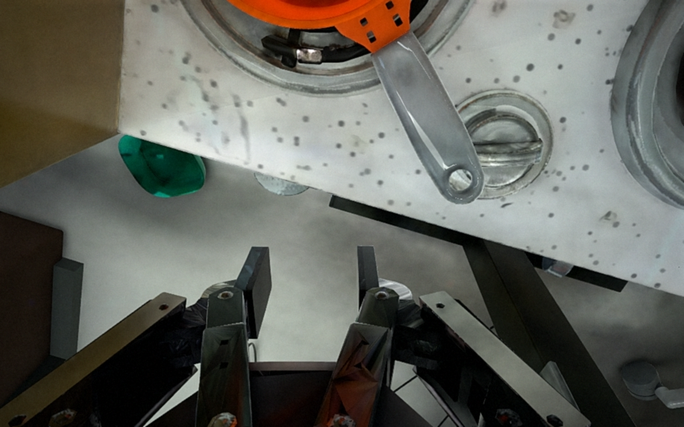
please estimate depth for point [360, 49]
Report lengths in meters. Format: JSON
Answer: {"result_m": 0.172}
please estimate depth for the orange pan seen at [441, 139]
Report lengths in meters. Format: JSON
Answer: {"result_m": 0.148}
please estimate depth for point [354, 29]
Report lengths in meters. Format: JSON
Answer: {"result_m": 0.143}
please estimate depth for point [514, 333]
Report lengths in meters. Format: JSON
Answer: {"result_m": 0.544}
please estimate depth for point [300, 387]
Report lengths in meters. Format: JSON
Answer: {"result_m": 0.108}
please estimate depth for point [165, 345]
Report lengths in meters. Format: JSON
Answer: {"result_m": 0.137}
